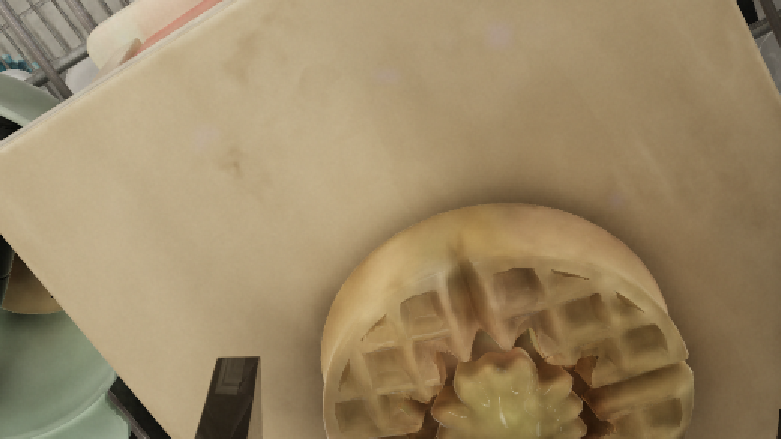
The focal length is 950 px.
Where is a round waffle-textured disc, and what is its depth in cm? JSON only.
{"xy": [506, 405], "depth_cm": 17.7}
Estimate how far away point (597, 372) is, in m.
0.18
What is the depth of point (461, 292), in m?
0.18
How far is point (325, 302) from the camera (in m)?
0.20
